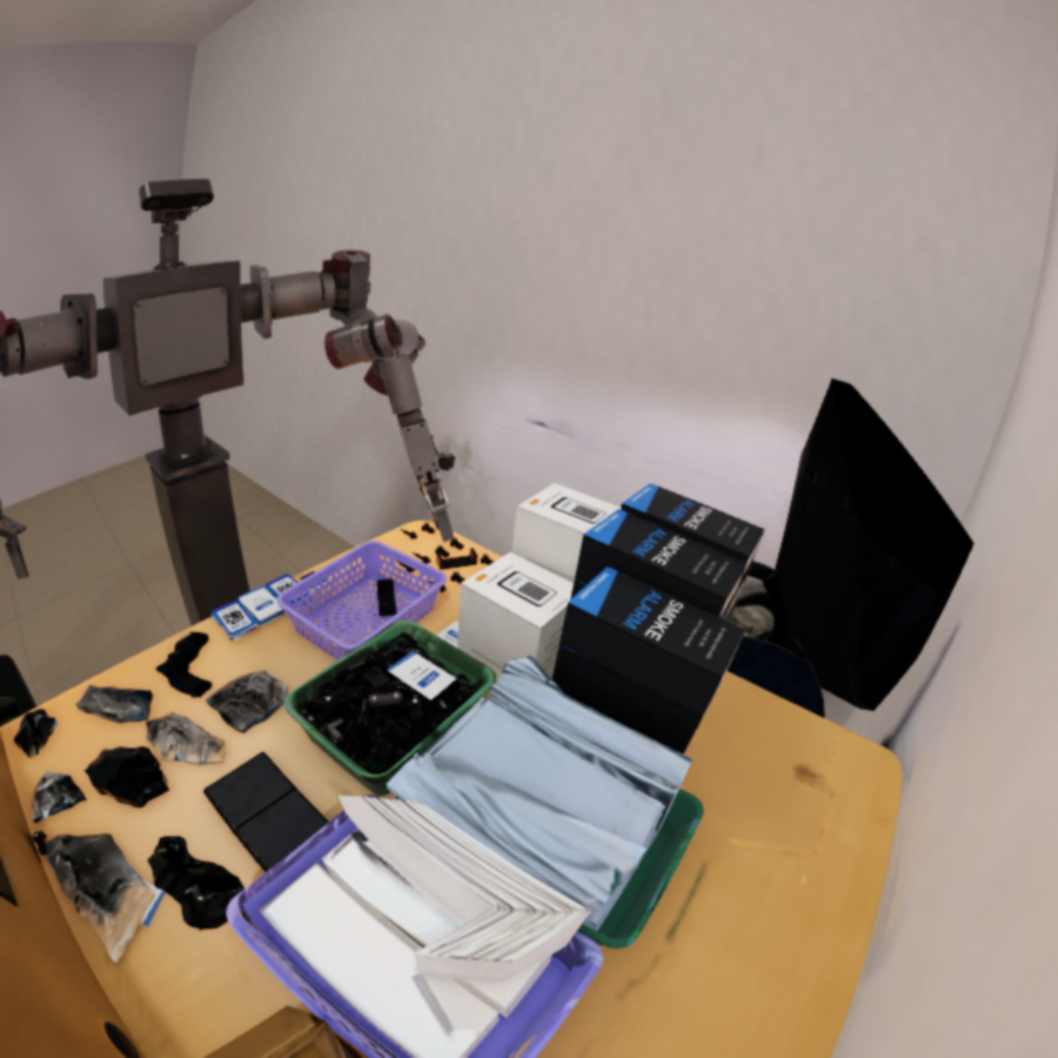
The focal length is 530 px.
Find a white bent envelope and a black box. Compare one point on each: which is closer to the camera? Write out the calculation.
White bent envelope: at (413, 861), depth ≈ 41.3 cm
Black box: at (677, 562), depth ≈ 60.1 cm
Comparison: 41.3 < 60.1
Closer to the camera: white bent envelope
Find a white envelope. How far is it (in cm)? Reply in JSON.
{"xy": [427, 1014], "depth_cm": 31.7}
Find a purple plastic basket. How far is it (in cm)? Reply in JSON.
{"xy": [369, 554], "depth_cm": 92.8}
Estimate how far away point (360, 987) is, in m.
0.33
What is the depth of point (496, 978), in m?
0.34
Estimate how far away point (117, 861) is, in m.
0.39
